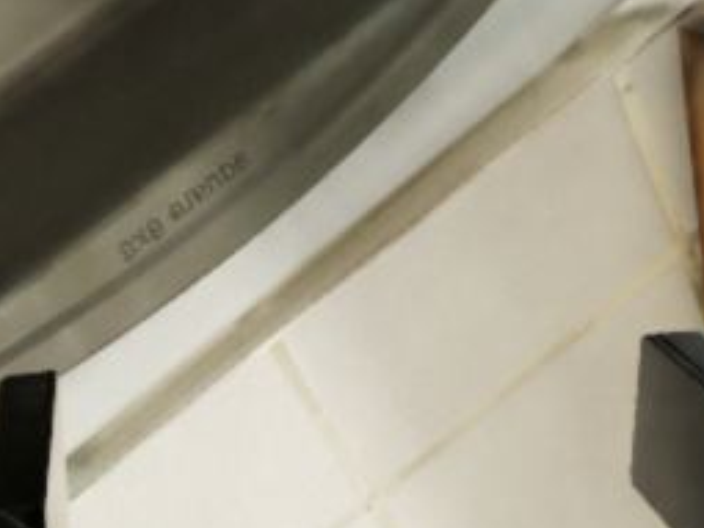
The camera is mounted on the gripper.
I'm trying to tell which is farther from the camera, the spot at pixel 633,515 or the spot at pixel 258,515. The spot at pixel 633,515 is more distant.
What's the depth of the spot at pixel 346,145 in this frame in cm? 23.5 centimetres or so.
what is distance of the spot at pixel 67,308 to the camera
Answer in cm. The depth is 21.6 centimetres.
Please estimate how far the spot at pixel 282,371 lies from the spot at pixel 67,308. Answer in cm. About 11.3 centimetres, straight-line.
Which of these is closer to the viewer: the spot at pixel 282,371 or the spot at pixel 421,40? The spot at pixel 421,40 is the nearer one.
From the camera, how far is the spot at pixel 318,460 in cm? Estimated at 33.7 centimetres.
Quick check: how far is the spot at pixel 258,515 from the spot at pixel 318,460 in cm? 2.1 centimetres
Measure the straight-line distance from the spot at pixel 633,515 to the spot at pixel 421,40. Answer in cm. roughly 21.6 centimetres
